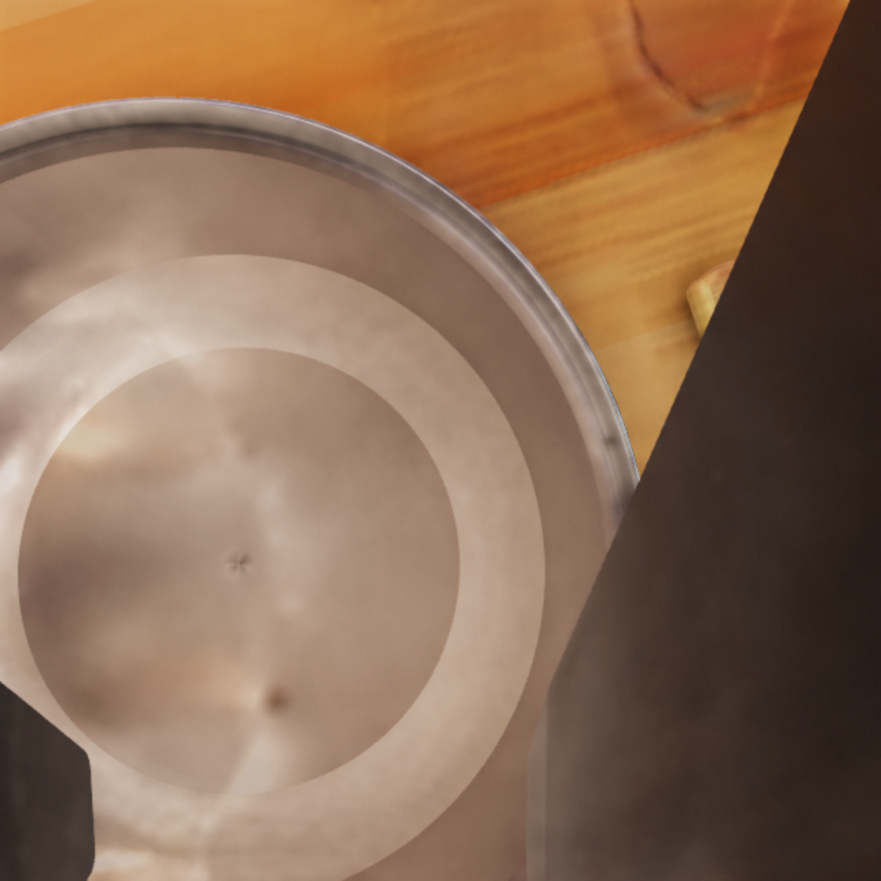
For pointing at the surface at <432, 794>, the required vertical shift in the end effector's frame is down.
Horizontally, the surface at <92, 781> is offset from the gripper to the left.
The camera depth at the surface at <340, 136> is 0.11 metres.
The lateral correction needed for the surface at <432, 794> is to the right.
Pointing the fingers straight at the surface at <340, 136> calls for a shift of 0.00 metres to the right and 0.07 metres up.
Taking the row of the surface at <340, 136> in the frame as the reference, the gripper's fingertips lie below it.
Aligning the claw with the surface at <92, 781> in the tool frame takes 0.04 metres to the left and 0.03 metres down.
